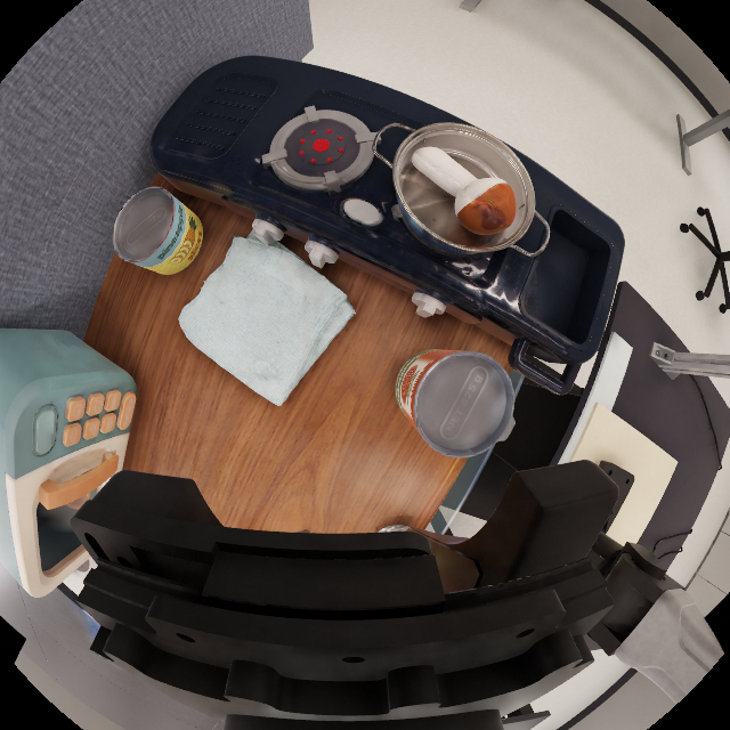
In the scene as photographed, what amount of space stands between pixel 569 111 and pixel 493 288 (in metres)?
1.567

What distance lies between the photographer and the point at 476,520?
39.08 inches

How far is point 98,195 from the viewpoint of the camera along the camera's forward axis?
188 mm

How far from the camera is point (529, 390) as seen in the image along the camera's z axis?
1.996 feet

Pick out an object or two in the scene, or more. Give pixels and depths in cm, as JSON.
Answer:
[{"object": "light blue towel", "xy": [244, 325], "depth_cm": 23.6}, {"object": "toy mushroom", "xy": [485, 196], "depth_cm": 16.4}, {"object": "red tomato sauce can", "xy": [473, 405], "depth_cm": 18.8}]

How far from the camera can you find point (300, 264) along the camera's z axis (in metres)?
0.237

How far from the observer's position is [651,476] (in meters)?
0.281

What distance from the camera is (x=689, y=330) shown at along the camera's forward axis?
39.51 inches

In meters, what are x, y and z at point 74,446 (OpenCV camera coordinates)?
(-0.224, 0.063, 0.167)

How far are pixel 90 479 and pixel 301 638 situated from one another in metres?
0.271

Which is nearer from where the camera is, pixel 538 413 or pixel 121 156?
pixel 121 156

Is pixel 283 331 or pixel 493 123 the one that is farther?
pixel 493 123

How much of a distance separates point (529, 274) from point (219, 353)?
0.253 meters

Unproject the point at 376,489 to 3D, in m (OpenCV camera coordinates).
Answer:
(0.011, 0.111, 0.267)

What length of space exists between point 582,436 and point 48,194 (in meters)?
0.539

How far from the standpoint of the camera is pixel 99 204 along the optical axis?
196mm

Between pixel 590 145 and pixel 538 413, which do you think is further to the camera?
pixel 590 145

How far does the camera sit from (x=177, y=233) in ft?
0.665
